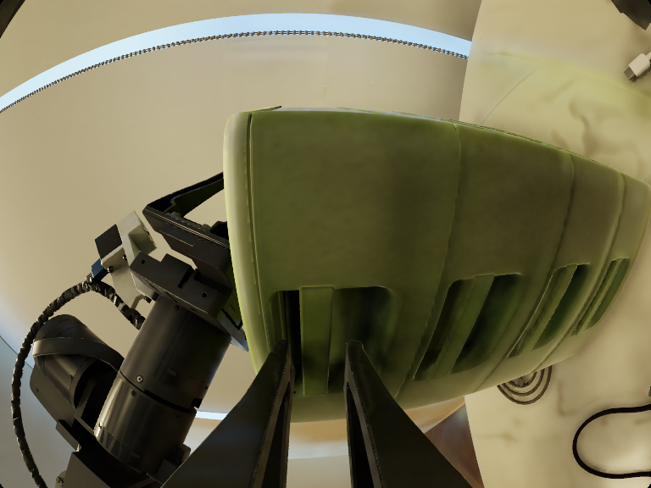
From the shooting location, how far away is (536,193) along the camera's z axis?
78 mm

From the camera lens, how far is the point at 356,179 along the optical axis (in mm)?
70

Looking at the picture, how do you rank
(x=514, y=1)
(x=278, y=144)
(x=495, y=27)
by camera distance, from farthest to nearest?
(x=495, y=27), (x=514, y=1), (x=278, y=144)

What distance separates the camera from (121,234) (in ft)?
0.575

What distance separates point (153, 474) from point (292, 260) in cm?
15.9

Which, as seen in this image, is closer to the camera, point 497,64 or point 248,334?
point 248,334

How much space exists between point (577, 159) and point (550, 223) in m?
0.032

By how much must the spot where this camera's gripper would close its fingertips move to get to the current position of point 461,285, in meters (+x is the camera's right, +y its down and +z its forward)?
(0.059, -0.022, 0.010)

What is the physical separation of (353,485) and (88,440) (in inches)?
6.73

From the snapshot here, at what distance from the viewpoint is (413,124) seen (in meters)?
0.069

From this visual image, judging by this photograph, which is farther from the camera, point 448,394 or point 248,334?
point 448,394

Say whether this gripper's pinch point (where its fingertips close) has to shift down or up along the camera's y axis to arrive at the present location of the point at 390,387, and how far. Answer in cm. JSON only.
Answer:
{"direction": "down", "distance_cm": 2.8}

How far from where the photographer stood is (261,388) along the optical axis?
0.065 meters

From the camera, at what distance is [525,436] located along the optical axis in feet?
0.646

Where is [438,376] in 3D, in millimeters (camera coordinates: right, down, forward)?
(54, 64, 116)

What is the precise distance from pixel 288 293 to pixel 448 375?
9.2 centimetres

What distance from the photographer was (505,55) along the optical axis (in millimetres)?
219

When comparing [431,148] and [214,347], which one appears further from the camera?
[214,347]

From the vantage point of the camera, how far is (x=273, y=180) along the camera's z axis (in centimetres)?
6.8

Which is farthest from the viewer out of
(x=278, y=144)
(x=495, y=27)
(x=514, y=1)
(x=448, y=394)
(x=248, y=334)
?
(x=495, y=27)

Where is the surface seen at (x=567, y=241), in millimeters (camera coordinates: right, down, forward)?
(105, -1, 89)

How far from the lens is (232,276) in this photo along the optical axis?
127 millimetres

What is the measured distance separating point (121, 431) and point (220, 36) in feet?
1.343

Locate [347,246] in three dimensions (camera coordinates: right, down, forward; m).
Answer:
(0.006, 0.001, 0.078)

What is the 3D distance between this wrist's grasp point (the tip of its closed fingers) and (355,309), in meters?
0.022

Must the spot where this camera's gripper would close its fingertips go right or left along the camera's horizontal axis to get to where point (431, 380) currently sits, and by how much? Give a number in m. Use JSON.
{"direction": "right", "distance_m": 0.055}

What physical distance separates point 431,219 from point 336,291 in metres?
0.042
